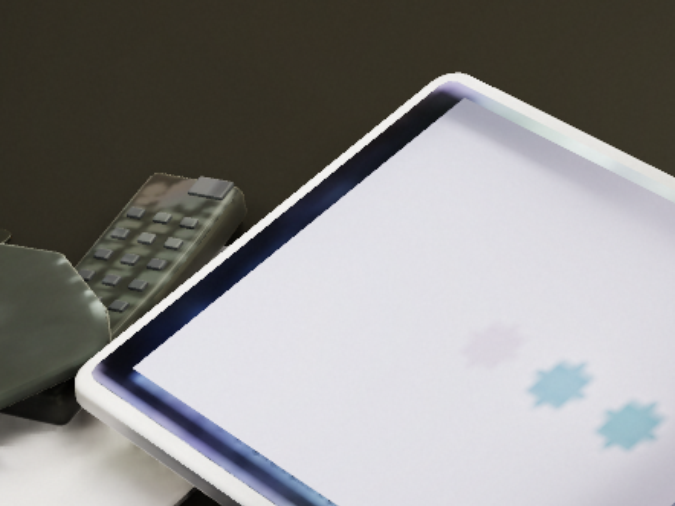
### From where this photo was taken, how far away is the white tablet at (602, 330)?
It's about 1.21 m away.

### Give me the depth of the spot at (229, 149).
Around 1.48 m.

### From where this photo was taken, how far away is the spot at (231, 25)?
Maybe 1.57 m.

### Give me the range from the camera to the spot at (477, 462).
It's roughly 1.18 m from the lens.

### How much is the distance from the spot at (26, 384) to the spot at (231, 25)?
Best guess: 0.31 m.

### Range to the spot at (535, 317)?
1.22 m or so.

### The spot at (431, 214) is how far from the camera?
The spot at (431, 214) sits about 1.29 m away.

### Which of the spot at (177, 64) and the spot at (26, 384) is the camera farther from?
The spot at (177, 64) is further.

